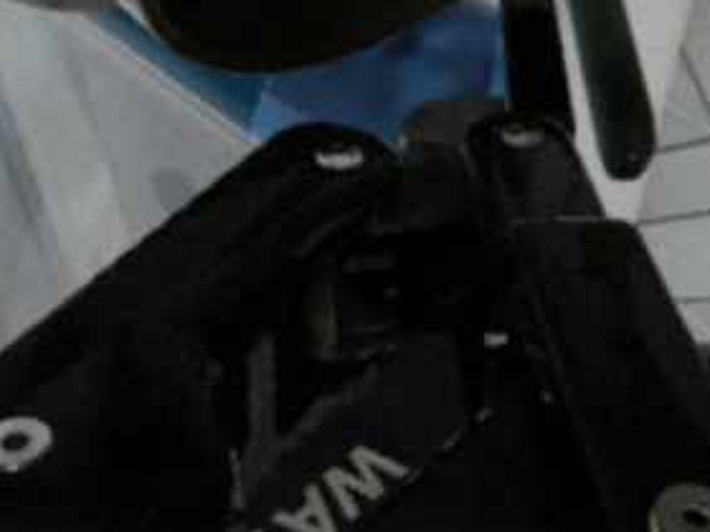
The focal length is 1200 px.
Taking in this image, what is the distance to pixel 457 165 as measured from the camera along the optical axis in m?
0.129

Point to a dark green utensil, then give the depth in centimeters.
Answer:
(612, 110), 17.4 centimeters

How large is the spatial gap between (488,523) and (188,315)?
0.030 m

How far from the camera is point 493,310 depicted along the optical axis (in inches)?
4.28

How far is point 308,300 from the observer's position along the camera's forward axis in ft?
0.405

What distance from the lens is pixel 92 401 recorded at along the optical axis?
89 mm

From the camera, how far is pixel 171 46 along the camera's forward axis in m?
0.155

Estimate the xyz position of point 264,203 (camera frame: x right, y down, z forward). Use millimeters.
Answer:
(-8, -6, 111)

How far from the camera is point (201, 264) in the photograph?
0.103 metres

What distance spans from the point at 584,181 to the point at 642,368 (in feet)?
0.110

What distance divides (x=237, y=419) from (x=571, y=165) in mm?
41

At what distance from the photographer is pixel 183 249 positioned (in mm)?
105

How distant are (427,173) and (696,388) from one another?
1.92 inches

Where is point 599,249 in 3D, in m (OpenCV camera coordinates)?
(0.020, -0.001, 0.099)

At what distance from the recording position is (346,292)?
0.397ft
